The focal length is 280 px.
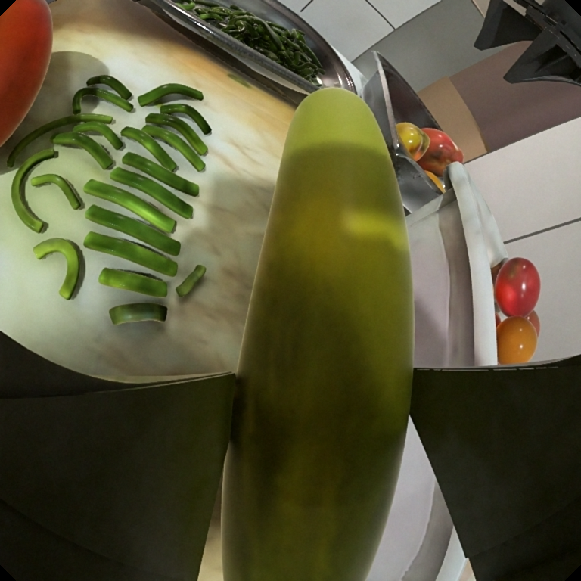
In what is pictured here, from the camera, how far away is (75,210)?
0.091 meters

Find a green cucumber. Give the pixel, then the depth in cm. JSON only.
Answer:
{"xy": [343, 283], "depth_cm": 7.8}

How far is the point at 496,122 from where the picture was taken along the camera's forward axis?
0.630 m

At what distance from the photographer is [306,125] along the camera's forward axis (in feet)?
0.394

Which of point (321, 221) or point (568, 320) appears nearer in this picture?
point (321, 221)

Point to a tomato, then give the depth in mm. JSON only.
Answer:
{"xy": [519, 290], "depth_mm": 249}

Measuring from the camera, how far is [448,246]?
0.195 m

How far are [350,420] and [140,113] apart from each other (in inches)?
6.91

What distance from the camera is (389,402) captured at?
7.0 centimetres

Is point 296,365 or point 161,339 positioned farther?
point 161,339

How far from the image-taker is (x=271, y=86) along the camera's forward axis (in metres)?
0.195

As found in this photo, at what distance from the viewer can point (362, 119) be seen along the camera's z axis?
119 millimetres

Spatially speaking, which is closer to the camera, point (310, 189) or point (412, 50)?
point (310, 189)

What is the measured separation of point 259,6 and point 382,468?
446 millimetres

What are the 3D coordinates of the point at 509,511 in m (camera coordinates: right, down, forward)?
(0.046, 0.047, 0.031)

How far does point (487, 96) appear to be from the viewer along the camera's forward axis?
2.235ft

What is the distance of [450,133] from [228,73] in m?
1.019

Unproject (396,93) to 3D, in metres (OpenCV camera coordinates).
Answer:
(0.183, -0.340, 0.366)

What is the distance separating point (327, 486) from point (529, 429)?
5.1 centimetres
